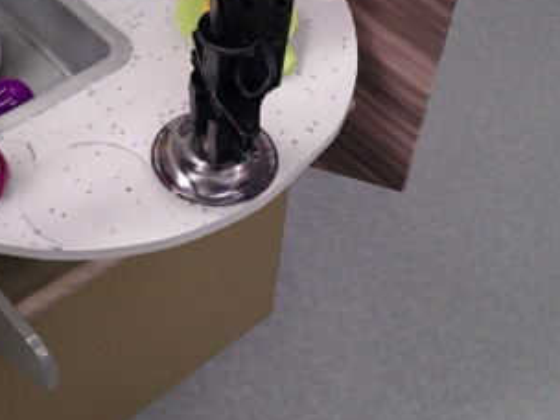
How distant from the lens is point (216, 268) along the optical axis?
3.469 ft

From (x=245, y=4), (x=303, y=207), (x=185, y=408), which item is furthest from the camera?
(x=303, y=207)

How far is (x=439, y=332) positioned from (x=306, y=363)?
17.8 centimetres

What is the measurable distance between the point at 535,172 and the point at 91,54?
2.754 feet

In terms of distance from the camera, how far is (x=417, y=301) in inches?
50.65

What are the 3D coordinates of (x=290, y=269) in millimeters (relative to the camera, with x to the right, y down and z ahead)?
(13, 79, 1301)

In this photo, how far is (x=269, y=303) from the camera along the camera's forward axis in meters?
1.229

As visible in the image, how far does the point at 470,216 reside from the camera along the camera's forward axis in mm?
1381

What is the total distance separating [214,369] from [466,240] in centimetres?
40.0

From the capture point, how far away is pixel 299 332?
124.3 centimetres

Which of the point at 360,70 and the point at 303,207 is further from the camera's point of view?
the point at 303,207

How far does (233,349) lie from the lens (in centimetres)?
122.1

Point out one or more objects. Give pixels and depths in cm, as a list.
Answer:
- silver pot lid [186,177]: 66.9 cm

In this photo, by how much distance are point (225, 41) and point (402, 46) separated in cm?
25.0

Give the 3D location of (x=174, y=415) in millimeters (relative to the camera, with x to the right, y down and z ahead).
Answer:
(-125, 242, 1160)

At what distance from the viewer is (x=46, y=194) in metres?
0.666

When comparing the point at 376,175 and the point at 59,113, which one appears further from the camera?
the point at 376,175

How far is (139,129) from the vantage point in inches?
27.90
